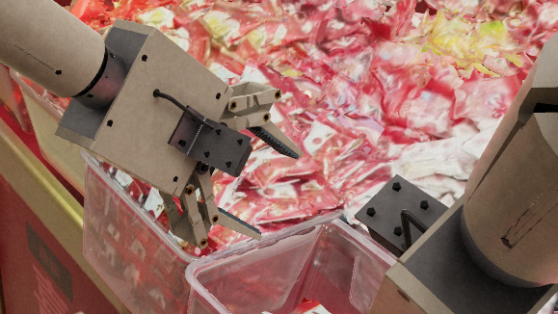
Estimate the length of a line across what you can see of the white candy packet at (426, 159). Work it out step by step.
Physical size ~ 5.8 cm
Edge pixels: (397, 163), (455, 156)
Size in pixels = sqrt((455 - 397)**2 + (163 - 156)**2) = 58 px
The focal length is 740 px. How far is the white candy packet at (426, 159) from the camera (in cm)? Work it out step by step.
Depth = focal length * physical size / size in pixels = 740 * 5.8 / 58 = 74.0 cm
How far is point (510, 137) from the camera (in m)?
0.163
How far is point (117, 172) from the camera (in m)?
0.701
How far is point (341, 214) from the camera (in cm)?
73.3
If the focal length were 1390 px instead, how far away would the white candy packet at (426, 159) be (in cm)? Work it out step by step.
Depth = focal length * physical size / size in pixels = 1390 * 5.8 / 58 = 139.0 cm
